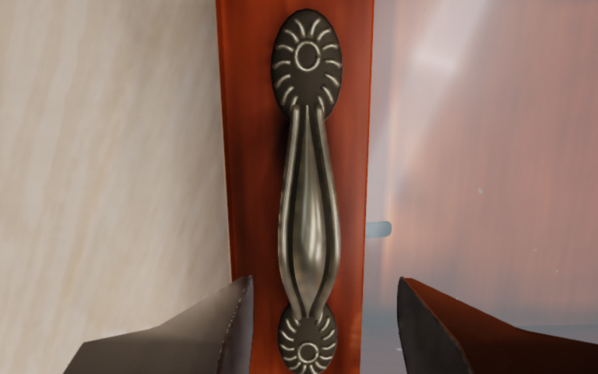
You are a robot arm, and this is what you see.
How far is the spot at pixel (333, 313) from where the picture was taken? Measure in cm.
11.7 cm.
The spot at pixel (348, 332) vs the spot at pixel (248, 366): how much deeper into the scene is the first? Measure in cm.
3.3 cm.
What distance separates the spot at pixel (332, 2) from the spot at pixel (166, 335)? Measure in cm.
5.3 cm.
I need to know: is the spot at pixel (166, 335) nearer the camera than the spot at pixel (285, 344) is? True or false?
True.
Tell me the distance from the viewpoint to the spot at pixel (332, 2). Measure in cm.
9.5 cm.
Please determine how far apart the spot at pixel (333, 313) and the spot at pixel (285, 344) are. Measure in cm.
1.0 cm.
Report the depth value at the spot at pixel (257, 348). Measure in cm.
12.0 cm.
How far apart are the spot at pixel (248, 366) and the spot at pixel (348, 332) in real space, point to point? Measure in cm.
3.6 cm.
